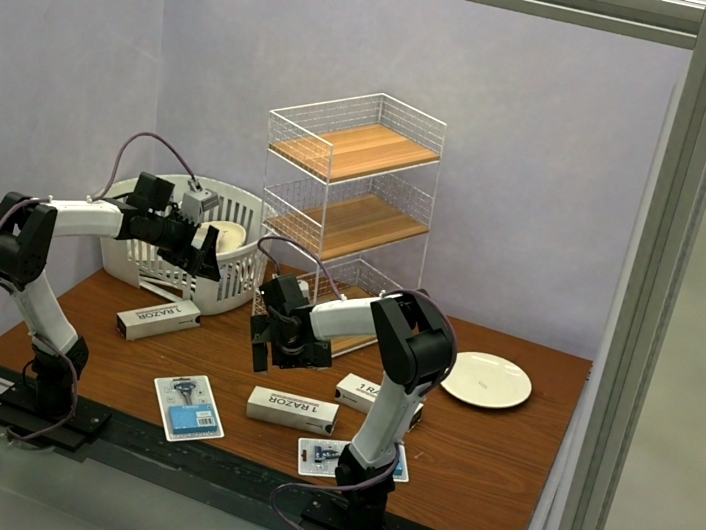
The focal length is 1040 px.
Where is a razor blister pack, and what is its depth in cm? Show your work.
Location: (190, 406)
Edge pixels: (161, 414), (215, 402)
Size in pixels = √((215 - 161)² + (414 - 402)²) = 55 px
Physical size ≈ 10.7 cm
Depth = focal length × physical size / size in pixels = 1040 × 10.7 / 55 = 202.3 cm
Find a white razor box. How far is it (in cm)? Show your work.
Location: (138, 325)
Edge pixels: (117, 327), (200, 312)
Size in pixels = √((200 - 117)² + (327 - 312)²) = 84 px
Physical size ≈ 17.5 cm
Depth = focal length × physical size / size in pixels = 1040 × 17.5 / 84 = 216.7 cm
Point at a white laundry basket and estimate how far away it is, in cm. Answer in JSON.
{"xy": [204, 299], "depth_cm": 224.7}
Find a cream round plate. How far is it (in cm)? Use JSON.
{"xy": [487, 373], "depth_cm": 219.9}
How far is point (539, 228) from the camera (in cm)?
223.3
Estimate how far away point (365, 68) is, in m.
2.24
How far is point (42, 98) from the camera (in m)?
2.07
